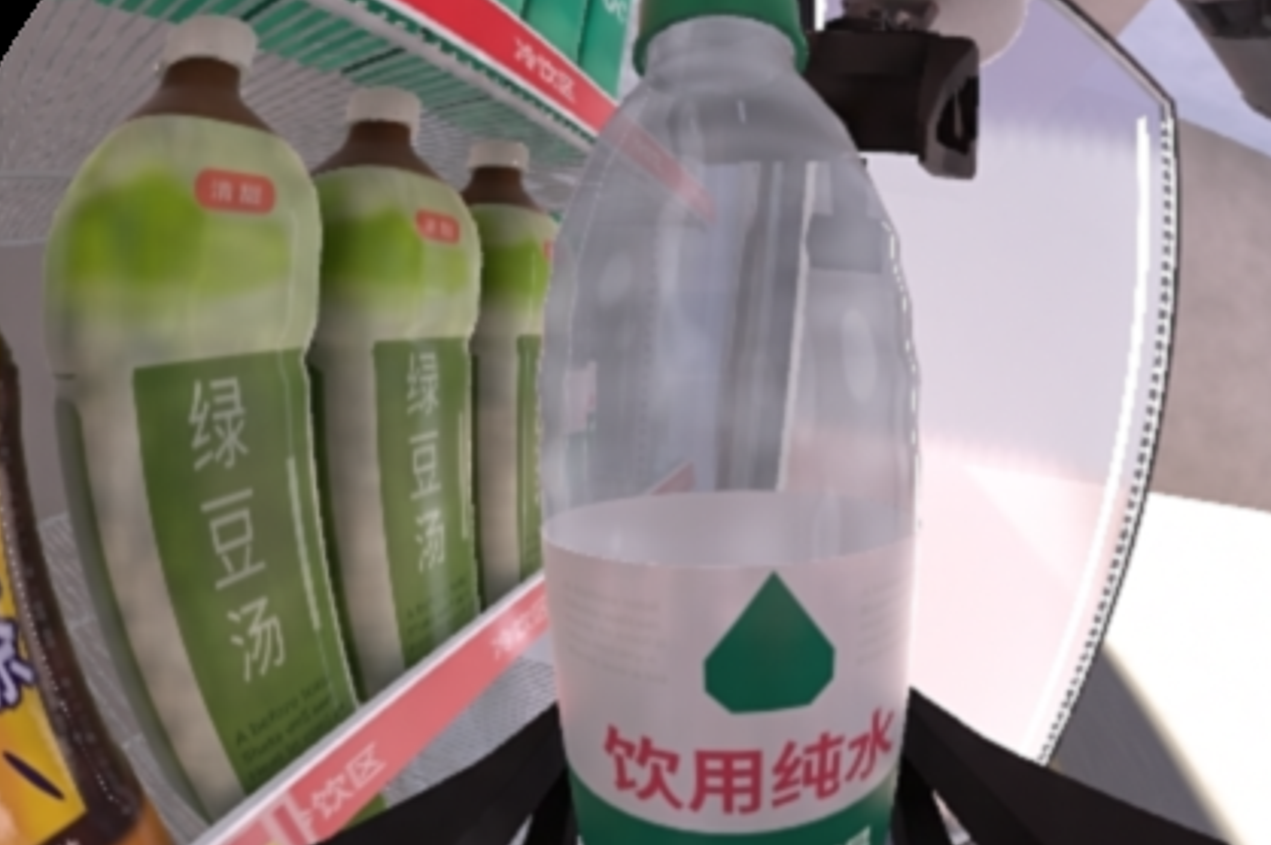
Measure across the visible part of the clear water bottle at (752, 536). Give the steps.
Real size ≈ 5.3 cm
Edges: (541, 536), (920, 536)
Size in pixels = 920 − 541 = 379 px
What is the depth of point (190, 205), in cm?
7.8
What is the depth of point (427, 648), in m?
0.200
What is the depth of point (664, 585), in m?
0.065
